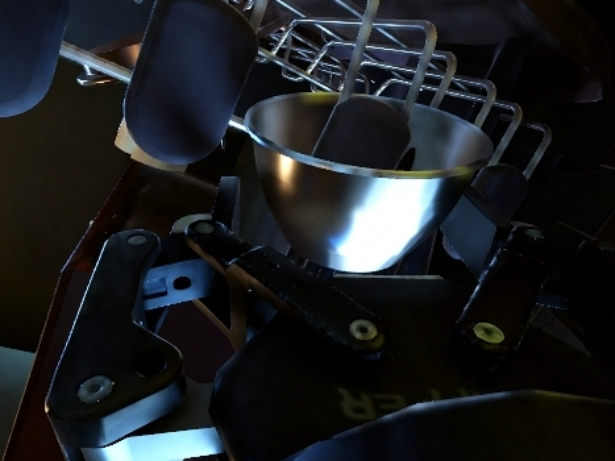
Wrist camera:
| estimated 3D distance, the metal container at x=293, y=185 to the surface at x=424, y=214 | 4.4 centimetres |
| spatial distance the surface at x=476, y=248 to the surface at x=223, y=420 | 11.0 centimetres |
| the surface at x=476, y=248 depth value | 14.6 centimetres |
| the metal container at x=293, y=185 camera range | 13.0 centimetres |
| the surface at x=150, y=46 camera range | 12.6 centimetres |
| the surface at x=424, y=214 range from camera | 13.1 centimetres |
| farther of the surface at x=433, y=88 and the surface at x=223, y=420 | the surface at x=433, y=88 |
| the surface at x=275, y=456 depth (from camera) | 6.2 centimetres |
